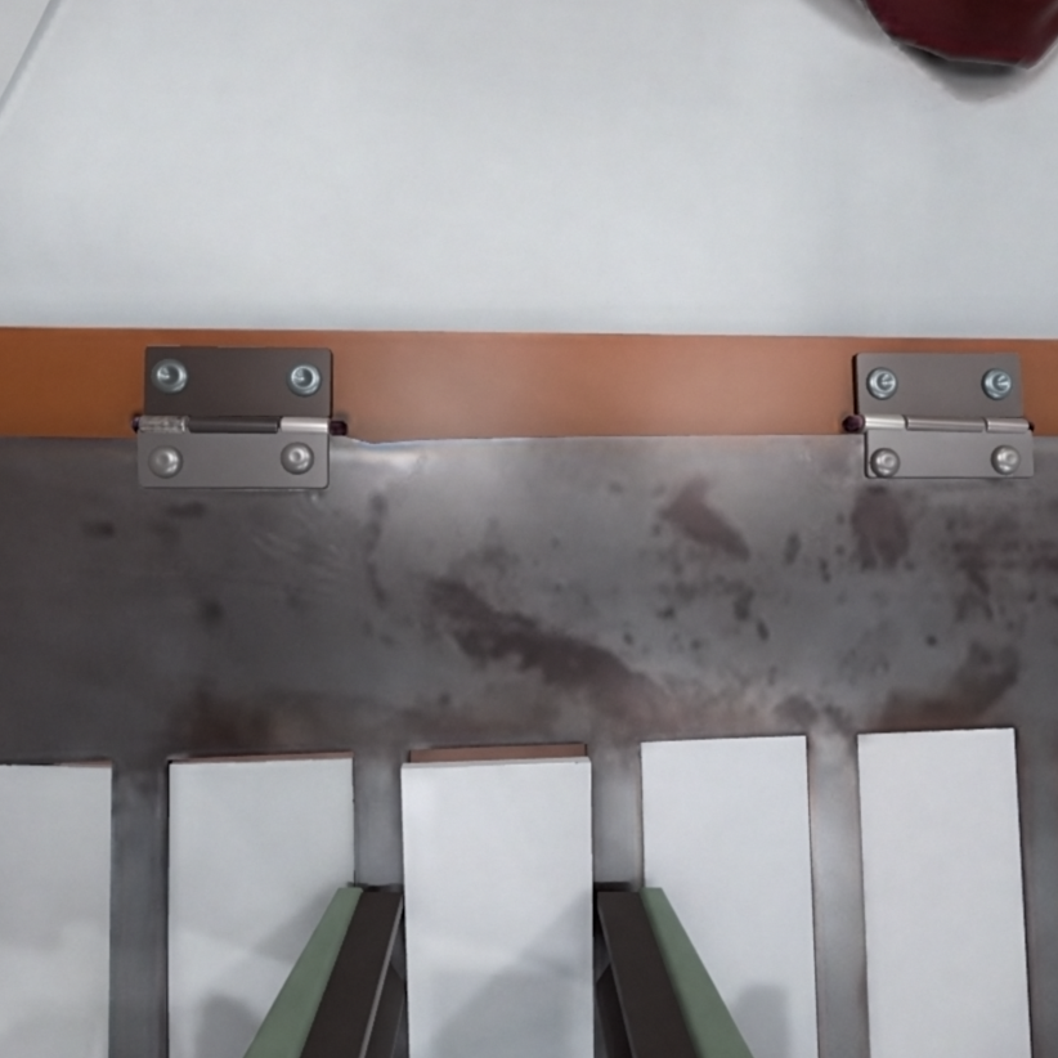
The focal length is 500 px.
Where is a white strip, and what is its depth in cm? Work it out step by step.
Pixel: (965, 820)
Opposite edges: (865, 921), (1023, 915)
Span in pixels = sqrt((1023 - 865)^2 + (921 - 915)^2) = 158 px
Real span ≈ 3.4 cm
Depth = focal length * real span / span in pixels = 500 * 3.4 / 158 = 10.8 cm
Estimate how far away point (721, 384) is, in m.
0.11
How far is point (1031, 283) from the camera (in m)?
0.13
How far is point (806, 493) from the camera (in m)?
0.10
